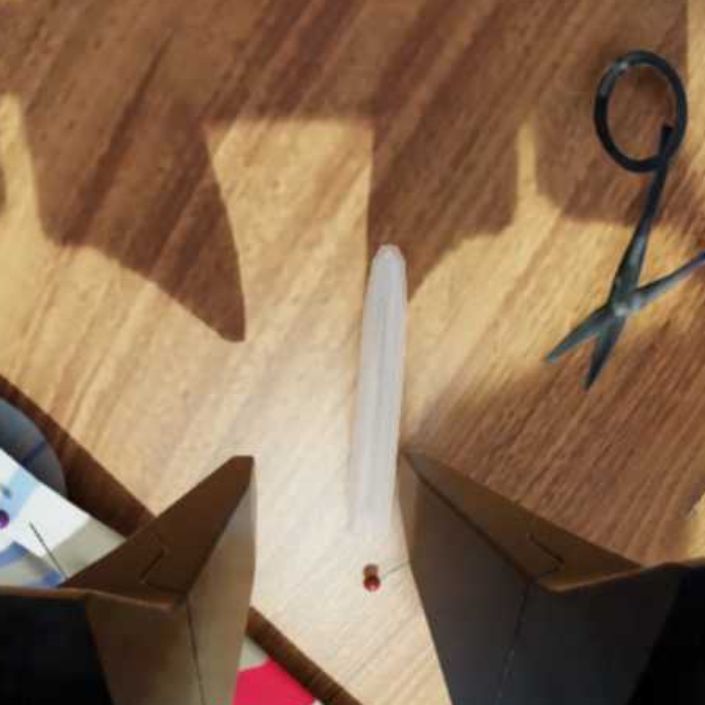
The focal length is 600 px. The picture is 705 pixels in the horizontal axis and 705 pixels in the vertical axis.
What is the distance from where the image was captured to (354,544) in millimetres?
153

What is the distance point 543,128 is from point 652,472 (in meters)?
0.10

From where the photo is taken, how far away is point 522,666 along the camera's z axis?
60 millimetres

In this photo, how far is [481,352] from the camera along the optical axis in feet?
0.46

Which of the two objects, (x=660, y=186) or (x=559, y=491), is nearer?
(x=660, y=186)

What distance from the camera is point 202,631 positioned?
0.06 metres

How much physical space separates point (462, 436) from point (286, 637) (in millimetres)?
79

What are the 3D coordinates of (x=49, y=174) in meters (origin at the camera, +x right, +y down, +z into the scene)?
(-0.063, -0.040, 0.114)

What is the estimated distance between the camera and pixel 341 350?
0.14 meters

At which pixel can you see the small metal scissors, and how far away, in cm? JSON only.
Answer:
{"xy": [622, 305], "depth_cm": 13.7}

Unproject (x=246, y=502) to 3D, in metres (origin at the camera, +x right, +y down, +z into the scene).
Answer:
(-0.016, 0.023, 0.089)

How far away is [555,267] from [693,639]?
10.5 cm

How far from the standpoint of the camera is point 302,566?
153 millimetres

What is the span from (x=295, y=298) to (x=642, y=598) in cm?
10.0

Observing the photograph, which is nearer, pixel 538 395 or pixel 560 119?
pixel 560 119

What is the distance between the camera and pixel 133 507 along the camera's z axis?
0.465 feet

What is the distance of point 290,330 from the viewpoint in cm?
13.2
